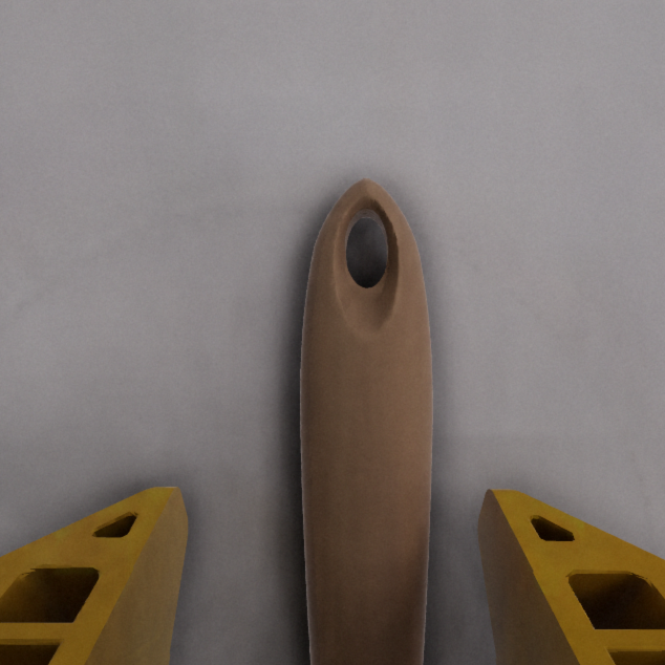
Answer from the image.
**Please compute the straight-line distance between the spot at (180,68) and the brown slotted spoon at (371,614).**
approximately 10.6 cm

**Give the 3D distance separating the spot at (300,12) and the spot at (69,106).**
approximately 4.8 cm

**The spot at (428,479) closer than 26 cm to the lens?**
yes

